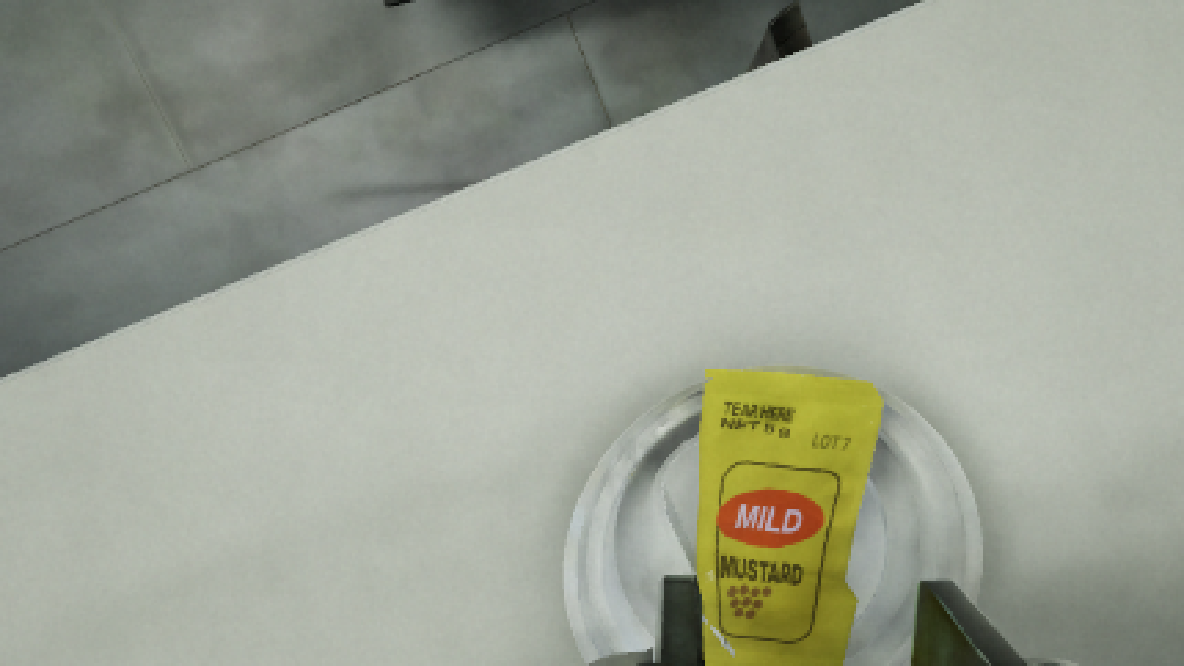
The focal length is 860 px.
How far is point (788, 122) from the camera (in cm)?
18.4
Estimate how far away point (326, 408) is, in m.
0.194
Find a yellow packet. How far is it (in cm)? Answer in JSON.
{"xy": [755, 433], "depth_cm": 18.1}
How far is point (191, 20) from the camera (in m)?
0.943
